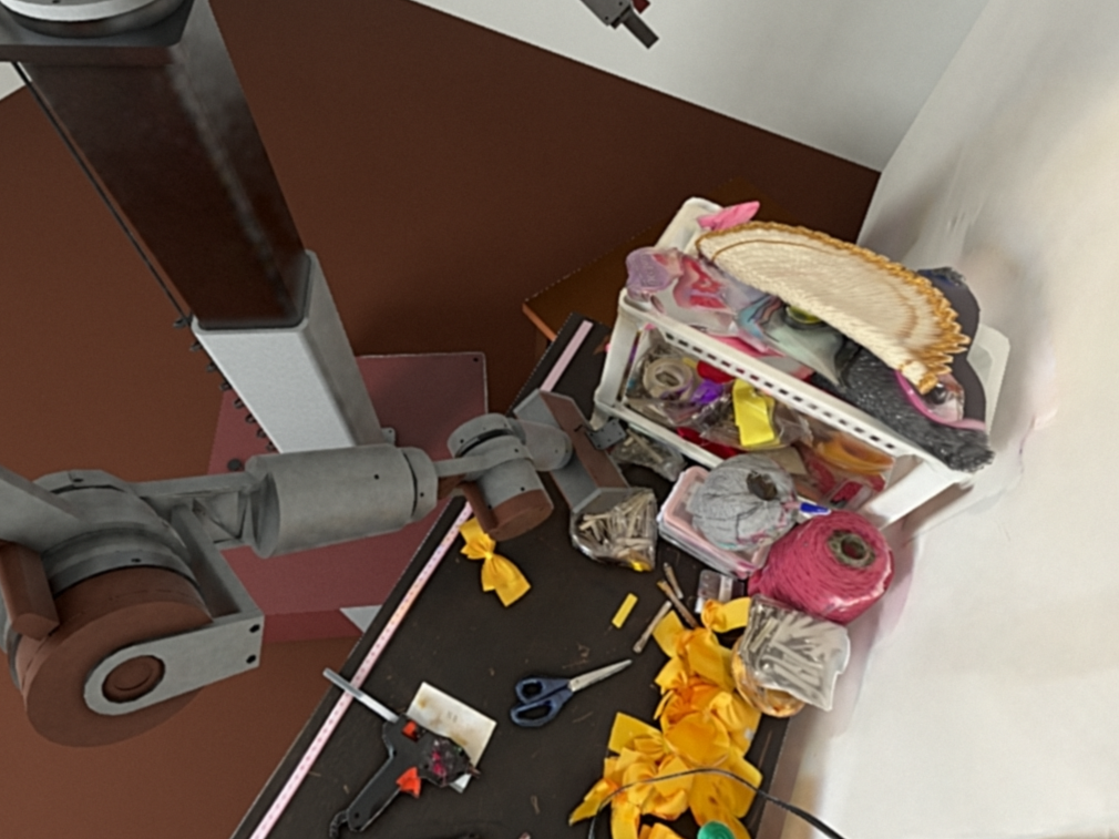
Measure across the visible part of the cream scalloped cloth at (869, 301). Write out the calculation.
Physical span: about 25.7 cm
Endpoints: (741, 223), (952, 353)
Span in pixels = sqrt((952 - 741)^2 + (353 - 223)^2) = 248 px
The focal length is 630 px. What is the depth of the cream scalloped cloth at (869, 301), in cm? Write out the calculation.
Distance = focal length * physical span / span in pixels = 630 * 25.7 / 248 = 65.3 cm
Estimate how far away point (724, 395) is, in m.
0.881
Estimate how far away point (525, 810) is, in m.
0.669
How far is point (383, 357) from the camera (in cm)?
146.7
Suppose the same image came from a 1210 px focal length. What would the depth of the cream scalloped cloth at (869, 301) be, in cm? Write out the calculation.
Distance = focal length * physical span / span in pixels = 1210 * 25.7 / 248 = 125.4 cm
